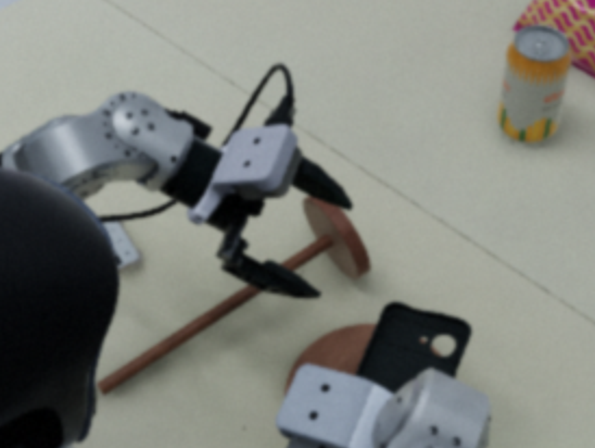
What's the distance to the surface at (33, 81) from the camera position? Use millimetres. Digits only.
1212
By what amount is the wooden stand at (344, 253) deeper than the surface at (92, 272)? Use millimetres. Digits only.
546
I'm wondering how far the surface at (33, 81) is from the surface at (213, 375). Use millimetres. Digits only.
438
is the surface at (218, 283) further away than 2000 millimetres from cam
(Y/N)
N
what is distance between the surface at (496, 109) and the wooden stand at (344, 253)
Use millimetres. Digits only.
294
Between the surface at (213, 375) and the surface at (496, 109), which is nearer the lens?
surface at (213, 375)
